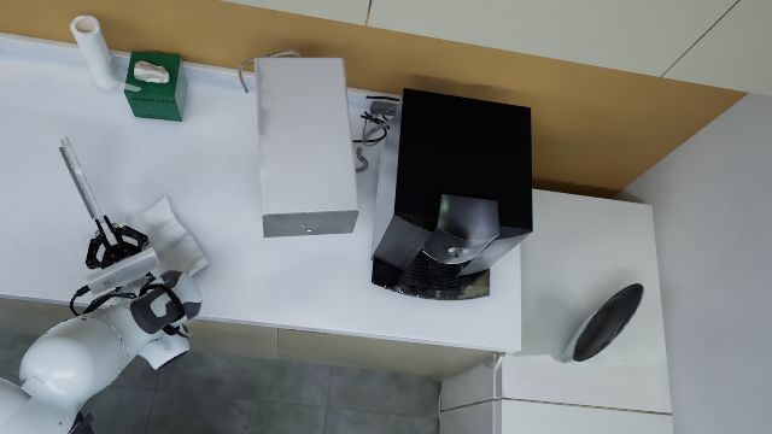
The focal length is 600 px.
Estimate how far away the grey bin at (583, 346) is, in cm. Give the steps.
Actual size ≈ 26.9 cm
Opposite edges: (567, 362), (643, 286)
Apparent size = √((643 - 567)² + (362 - 286)²) = 107 px
Depth = focal length × actual size / apparent size = 600 × 26.9 / 107 = 150.8 cm
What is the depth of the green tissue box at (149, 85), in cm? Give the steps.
Actual size ≈ 17.9 cm
Opposite edges: (109, 81), (186, 89)
Apparent size = √((186 - 109)² + (89 - 81)²) = 77 px
Depth = focal length × actual size / apparent size = 600 × 17.9 / 77 = 139.5 cm
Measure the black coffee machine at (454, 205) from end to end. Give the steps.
Actual size ≈ 46.8 cm
Opposite edges: (445, 299), (466, 97)
Apparent size = √((466 - 445)² + (299 - 97)²) = 203 px
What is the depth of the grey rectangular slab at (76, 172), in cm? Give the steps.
Actual size ≈ 18.7 cm
Opposite edges: (61, 139), (99, 221)
Apparent size = √((99 - 61)² + (221 - 139)²) = 90 px
Depth = focal length × actual size / apparent size = 600 × 18.7 / 90 = 124.7 cm
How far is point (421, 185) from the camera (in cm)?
118.5
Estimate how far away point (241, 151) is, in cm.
149.4
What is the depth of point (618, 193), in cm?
200.7
